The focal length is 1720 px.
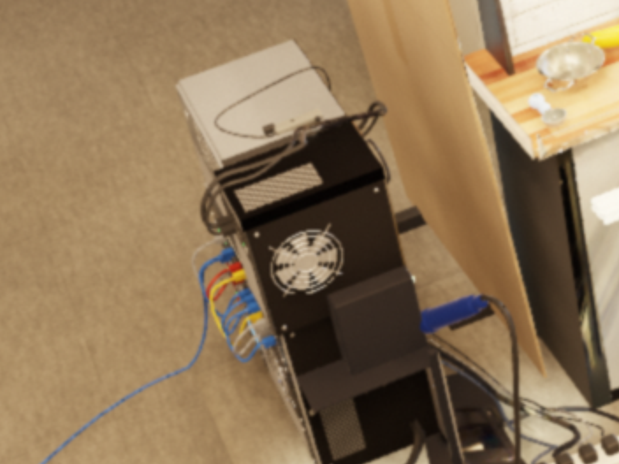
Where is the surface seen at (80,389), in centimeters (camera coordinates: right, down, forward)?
(-39.6, 27.2, 297.3)

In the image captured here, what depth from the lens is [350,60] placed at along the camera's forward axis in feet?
11.896

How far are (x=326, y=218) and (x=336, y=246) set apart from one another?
52 millimetres

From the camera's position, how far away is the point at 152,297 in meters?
3.132

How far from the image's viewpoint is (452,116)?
2.546 metres

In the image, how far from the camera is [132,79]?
12.309 ft

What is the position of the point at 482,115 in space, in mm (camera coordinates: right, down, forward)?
(339, -229, 3366)

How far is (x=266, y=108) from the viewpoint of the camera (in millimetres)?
2551

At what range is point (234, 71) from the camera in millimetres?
2652

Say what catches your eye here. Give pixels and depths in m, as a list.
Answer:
- silver metal bowl (575, 62): 2.483 m

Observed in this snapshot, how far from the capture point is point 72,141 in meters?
3.607

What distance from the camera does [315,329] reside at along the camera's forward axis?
2505 millimetres
